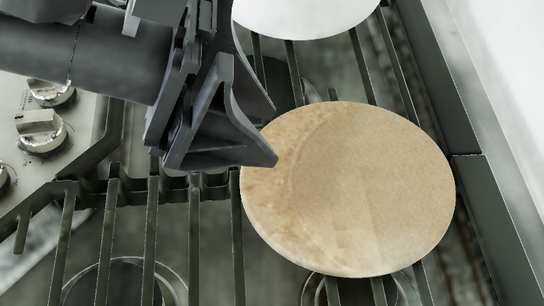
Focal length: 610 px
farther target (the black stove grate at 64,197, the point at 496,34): The point at 496,34
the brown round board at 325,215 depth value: 50 cm
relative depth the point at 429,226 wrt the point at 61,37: 13 cm
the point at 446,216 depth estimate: 50 cm
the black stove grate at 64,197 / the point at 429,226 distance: 31 cm
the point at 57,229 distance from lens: 57 cm
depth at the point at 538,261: 54 cm
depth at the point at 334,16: 61 cm
